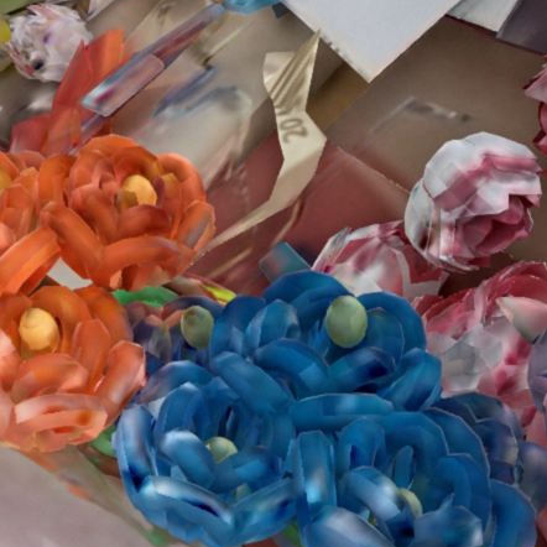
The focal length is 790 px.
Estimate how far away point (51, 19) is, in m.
0.470
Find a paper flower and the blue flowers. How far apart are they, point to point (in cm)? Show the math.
Paper flower: at (472, 178), depth ≈ 23.2 cm
Blue flowers: at (334, 458), depth ≈ 15.4 cm
Offset across the image ≈ 9.1 cm
Depth offset = 23.2 - 15.4 = 7.8 cm
Distance = √(offset across the image² + depth offset²) = √(9.1² + 7.8²) = 12.0 cm
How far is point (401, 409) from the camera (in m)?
0.156
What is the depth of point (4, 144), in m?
0.479
